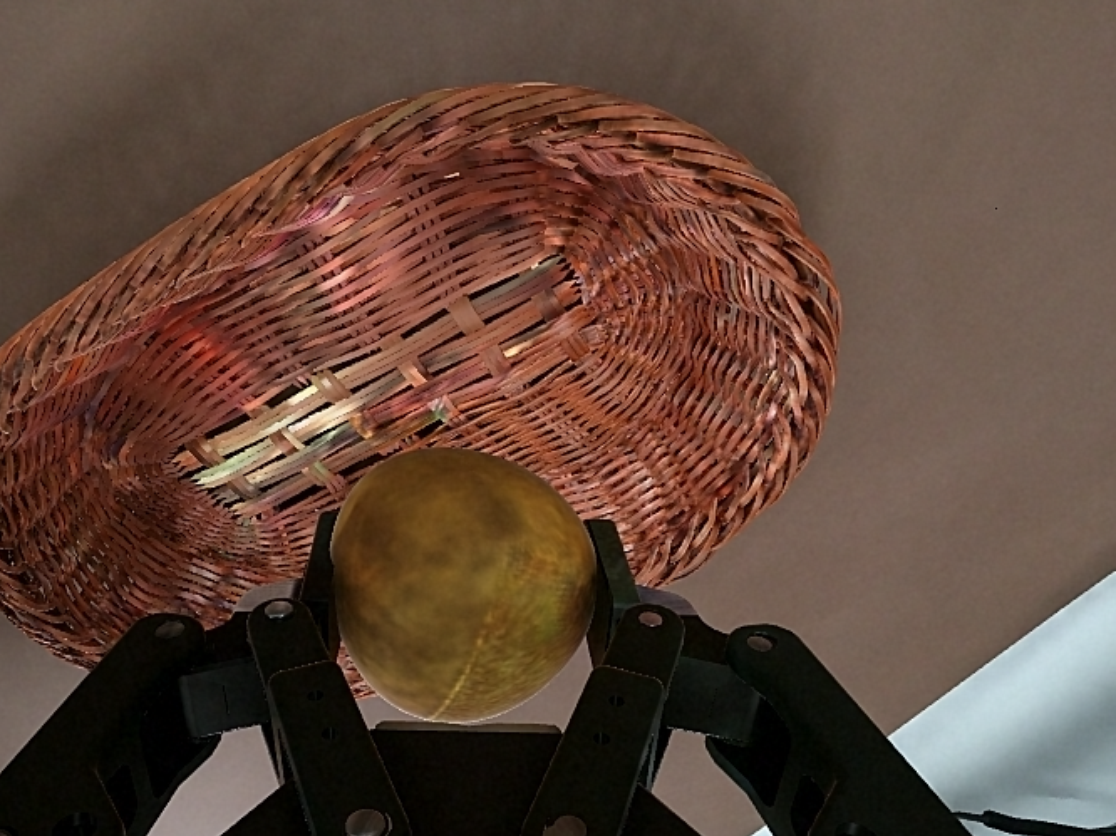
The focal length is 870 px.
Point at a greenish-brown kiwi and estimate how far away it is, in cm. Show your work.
Location: (436, 600)
Edges: (335, 585), (596, 585)
Size in the image = 596 - 335 = 261 px
Physical size ≈ 5.4 cm
Distance from the camera = focal length × physical size / size in the image = 870 × 5.4 / 261 = 18.0 cm
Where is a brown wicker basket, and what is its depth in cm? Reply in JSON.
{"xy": [141, 381], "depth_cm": 35.1}
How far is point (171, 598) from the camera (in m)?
0.416
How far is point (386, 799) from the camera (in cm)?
11.7
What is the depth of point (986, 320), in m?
0.385
